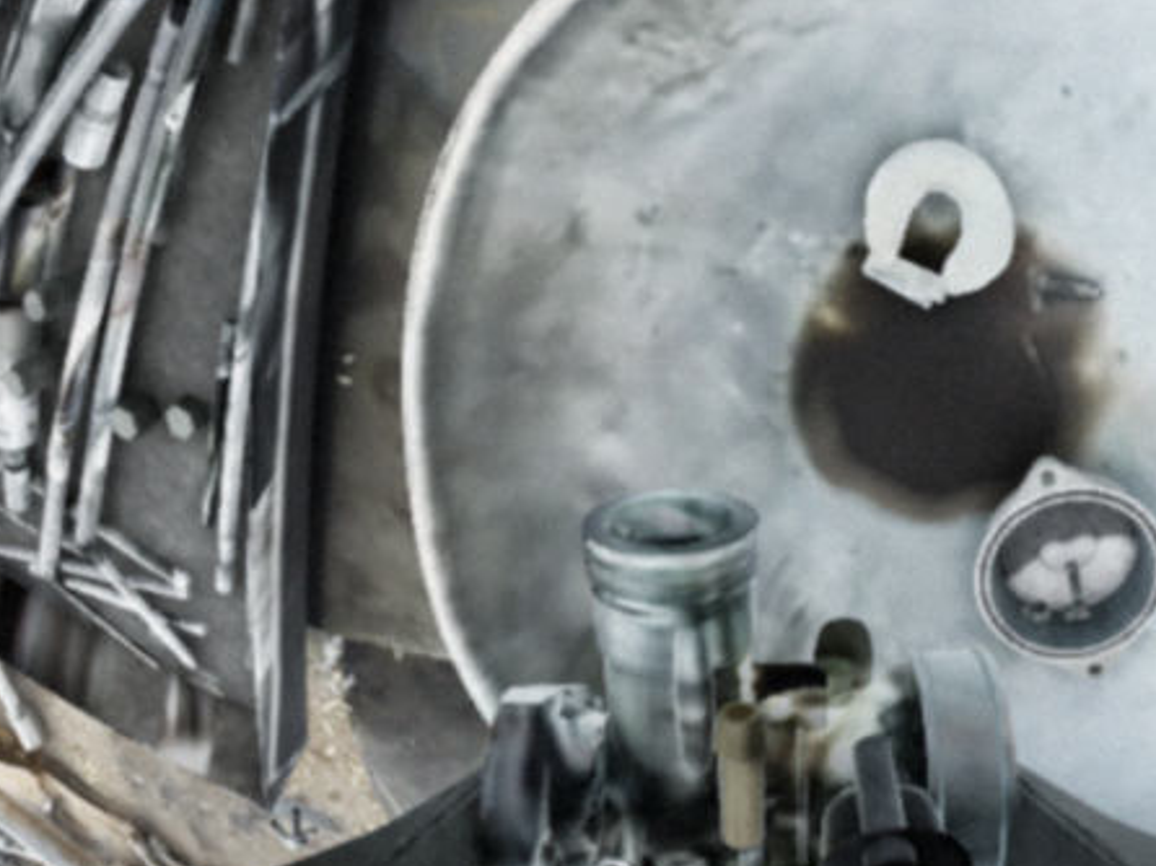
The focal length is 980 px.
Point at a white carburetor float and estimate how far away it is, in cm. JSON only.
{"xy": [955, 162], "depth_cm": 23.6}
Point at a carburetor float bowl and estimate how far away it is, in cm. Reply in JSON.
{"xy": [1097, 569], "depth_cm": 27.3}
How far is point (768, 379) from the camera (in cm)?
27.1
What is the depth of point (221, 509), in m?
0.326
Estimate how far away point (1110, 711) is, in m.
0.270
